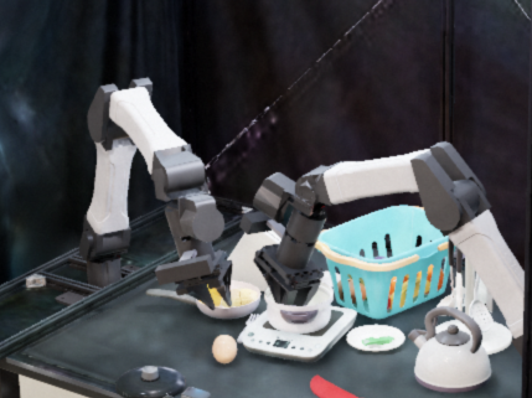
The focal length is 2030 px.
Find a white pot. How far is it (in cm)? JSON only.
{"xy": [282, 319], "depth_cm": 344.0}
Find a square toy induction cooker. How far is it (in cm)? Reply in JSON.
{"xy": [287, 344], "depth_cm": 343.1}
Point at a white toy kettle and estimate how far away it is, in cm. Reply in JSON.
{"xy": [448, 367], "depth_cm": 328.2}
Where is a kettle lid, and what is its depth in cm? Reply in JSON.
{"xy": [453, 334], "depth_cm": 330.9}
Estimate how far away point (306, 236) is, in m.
3.386
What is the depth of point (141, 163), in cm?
399.4
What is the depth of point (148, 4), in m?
3.915
